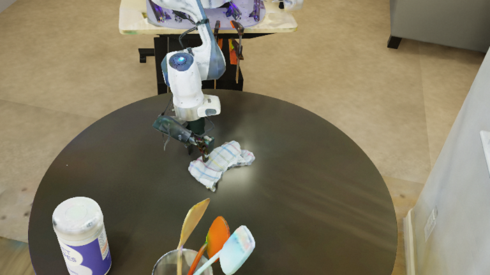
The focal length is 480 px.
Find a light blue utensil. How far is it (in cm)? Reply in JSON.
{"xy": [230, 254], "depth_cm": 103.9}
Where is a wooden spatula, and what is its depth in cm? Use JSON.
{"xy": [195, 218], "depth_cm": 107.3}
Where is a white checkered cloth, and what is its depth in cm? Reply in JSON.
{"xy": [205, 172], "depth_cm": 149.4}
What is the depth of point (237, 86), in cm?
273.1
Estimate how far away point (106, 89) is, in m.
2.984
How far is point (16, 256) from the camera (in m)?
2.075
